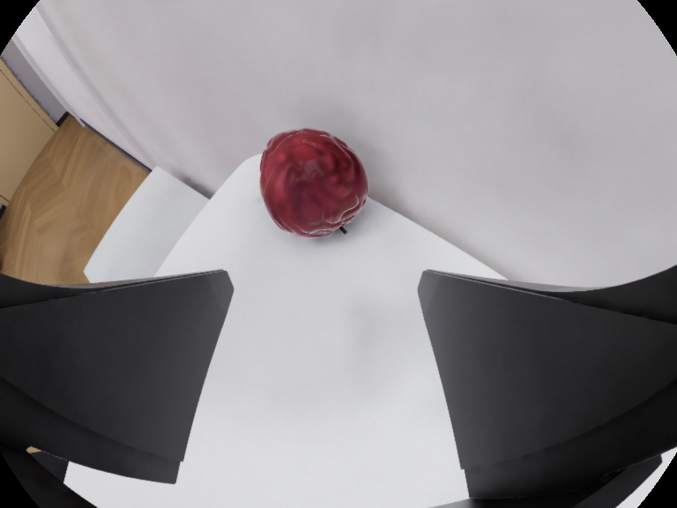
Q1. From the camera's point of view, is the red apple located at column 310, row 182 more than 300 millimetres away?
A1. no

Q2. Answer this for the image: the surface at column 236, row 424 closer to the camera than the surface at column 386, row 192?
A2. yes

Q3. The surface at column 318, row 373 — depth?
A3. 162 millimetres

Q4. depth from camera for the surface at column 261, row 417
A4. 151 millimetres

